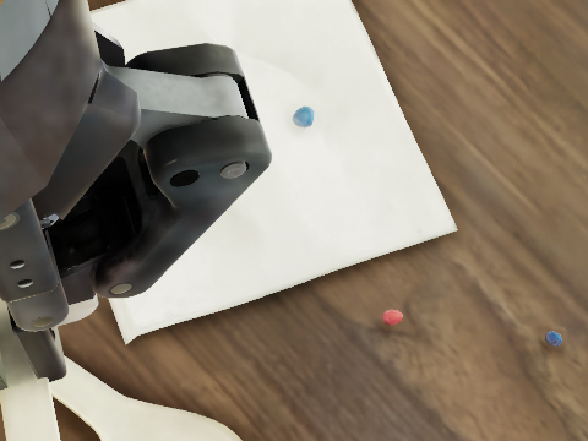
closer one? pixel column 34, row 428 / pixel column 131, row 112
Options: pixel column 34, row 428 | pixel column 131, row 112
pixel column 131, row 112
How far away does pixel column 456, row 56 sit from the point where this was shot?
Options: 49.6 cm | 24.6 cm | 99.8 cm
49.6 cm
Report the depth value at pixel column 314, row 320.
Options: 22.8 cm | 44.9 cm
44.9 cm
